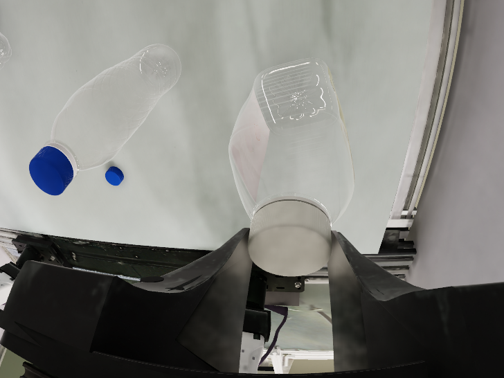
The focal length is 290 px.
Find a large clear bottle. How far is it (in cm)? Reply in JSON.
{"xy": [309, 156], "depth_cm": 14.9}
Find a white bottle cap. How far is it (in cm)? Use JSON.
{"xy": [287, 240], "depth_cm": 13.3}
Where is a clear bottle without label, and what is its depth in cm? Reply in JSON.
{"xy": [111, 106], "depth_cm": 16.8}
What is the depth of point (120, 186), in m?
0.416
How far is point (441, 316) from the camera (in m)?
0.032
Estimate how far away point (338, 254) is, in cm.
12.1
